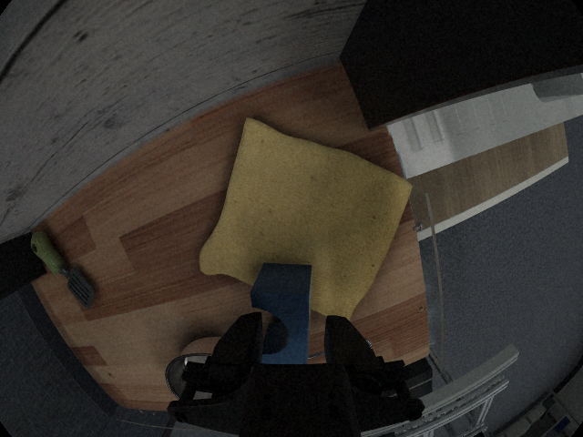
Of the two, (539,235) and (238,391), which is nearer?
(238,391)

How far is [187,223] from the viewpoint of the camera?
0.150 metres

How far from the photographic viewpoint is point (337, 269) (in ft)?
0.486

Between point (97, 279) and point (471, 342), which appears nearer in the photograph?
point (97, 279)

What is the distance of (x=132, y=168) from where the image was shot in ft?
0.464

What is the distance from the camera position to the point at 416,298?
0.164 meters

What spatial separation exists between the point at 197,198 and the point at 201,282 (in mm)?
59

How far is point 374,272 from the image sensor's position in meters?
0.149

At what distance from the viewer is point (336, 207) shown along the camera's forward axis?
0.140 meters

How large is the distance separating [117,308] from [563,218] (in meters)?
1.810

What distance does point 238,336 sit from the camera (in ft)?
0.332

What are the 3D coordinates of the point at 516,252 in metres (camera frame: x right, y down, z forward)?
(1.062, 0.162, 0.805)

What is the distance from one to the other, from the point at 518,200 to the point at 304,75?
117.3cm

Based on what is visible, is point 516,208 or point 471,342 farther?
point 471,342

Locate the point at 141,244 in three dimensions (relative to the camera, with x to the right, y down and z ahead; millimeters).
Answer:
(-108, 19, 154)

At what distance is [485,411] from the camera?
0.254m

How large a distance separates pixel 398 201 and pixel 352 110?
0.203 feet
